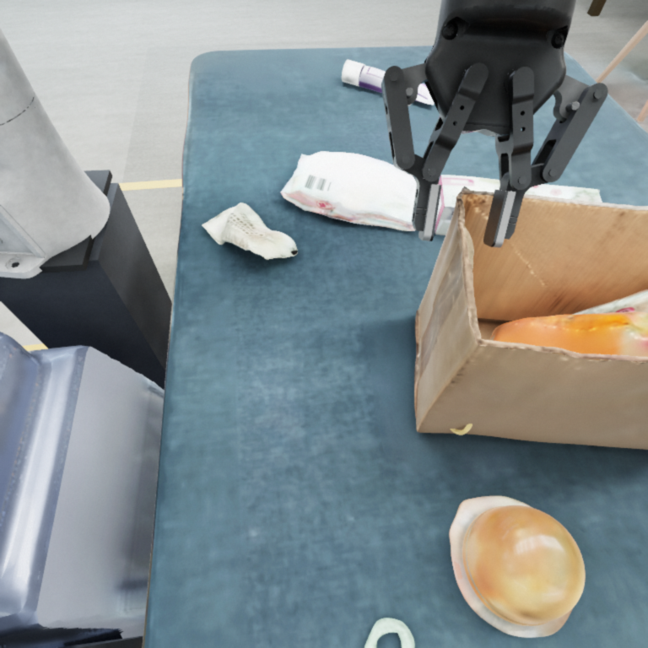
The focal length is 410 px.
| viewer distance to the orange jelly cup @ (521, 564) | 266 millimetres |
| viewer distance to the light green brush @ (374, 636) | 282 millimetres |
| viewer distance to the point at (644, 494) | 343 millimetres |
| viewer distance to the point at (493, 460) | 355 millimetres |
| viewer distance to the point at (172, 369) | 395 millimetres |
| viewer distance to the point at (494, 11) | 220 millimetres |
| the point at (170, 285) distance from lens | 1405 millimetres |
